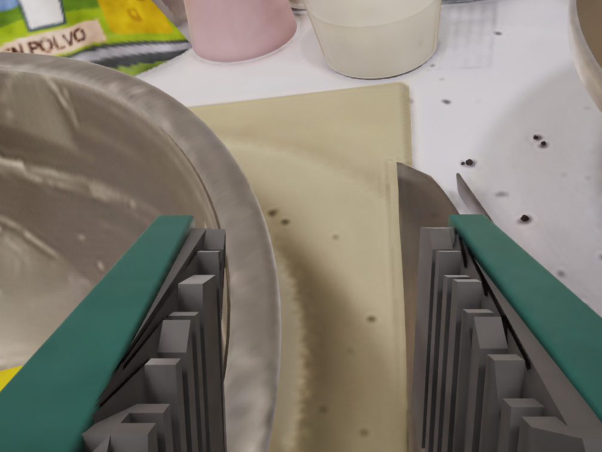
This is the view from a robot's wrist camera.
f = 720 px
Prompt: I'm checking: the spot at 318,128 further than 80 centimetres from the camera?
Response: No.

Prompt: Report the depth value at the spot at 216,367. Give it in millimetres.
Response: 66 millimetres.

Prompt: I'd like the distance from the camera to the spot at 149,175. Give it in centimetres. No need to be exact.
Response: 25 centimetres.

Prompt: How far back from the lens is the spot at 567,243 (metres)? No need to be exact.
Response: 0.33 metres.

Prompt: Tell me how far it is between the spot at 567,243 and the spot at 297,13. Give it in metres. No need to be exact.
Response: 0.31 metres.

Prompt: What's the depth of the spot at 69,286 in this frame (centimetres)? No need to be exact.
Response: 31 centimetres.

